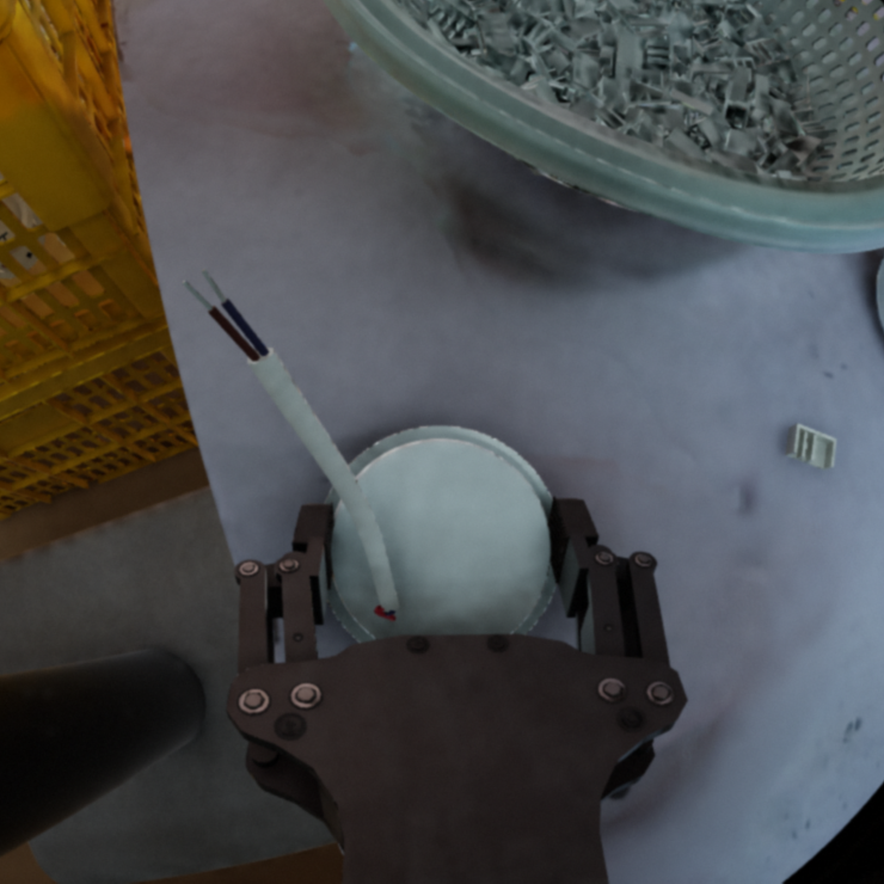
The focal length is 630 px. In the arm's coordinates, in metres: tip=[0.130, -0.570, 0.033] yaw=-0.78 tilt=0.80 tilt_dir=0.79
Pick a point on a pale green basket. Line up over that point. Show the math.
Pale green basket: pixel (853, 203)
Spot straight below the gripper: (437, 529)
Error right in the picture ≈ 0.114 m
Error up in the picture ≈ 0.072 m
Picture right, in the arm's axes = (cos(yaw), sin(yaw)) = (cos(-0.78), sin(-0.78)) = (0.711, -0.703)
Picture up, in the arm's axes = (-sin(yaw), cos(yaw)) = (0.703, 0.711)
Move = error right × picture right + error up × picture up = 0.114 × (0.711, -0.703) + 0.072 × (0.703, 0.711) = (0.132, -0.029) m
New position = tip + move = (0.130, -0.570) + (0.132, -0.029) = (0.262, -0.599) m
Length of the move = √(0.132² + (-0.029)²) = 0.135 m
Already lined up (within 0.02 m)? 0.135 ≥ 0.02, so no
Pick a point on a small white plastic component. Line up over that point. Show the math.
Small white plastic component: pixel (822, 447)
Spot straight below the gripper: (437, 529)
Error right in the picture ≈ 0.153 m
Error up in the picture ≈ 0.025 m
Picture right, in the arm's axes = (cos(yaw), sin(yaw)) = (cos(-0.78), sin(-0.78)) = (0.711, -0.703)
Picture up, in the arm's axes = (-sin(yaw), cos(yaw)) = (0.703, 0.711)
Move = error right × picture right + error up × picture up = 0.153 × (0.711, -0.703) + 0.025 × (0.703, 0.711) = (0.126, -0.090) m
New position = tip + move = (0.130, -0.570) + (0.126, -0.090) = (0.256, -0.660) m
Length of the move = √(0.126² + (-0.090)²) = 0.155 m
Already lined up (within 0.02 m)? 0.155 ≥ 0.02, so no
